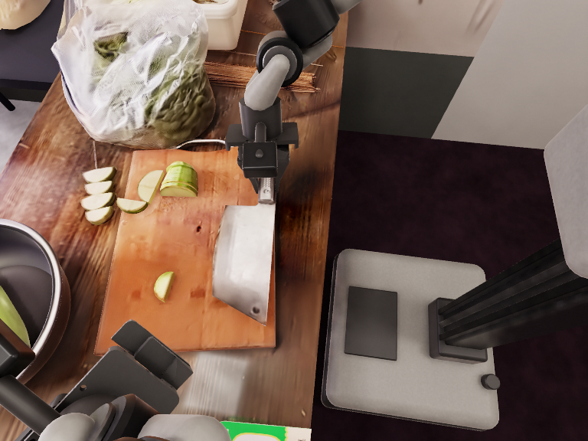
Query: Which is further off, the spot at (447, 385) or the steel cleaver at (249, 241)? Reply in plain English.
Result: The spot at (447, 385) sits farther back.
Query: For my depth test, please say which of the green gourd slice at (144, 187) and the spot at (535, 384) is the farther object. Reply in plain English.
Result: Probably the spot at (535, 384).
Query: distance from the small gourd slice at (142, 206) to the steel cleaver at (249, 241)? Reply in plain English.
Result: 201 millimetres
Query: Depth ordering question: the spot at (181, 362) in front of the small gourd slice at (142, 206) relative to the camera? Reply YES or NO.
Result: YES
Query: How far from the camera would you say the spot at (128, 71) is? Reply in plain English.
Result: Its depth is about 622 millimetres.
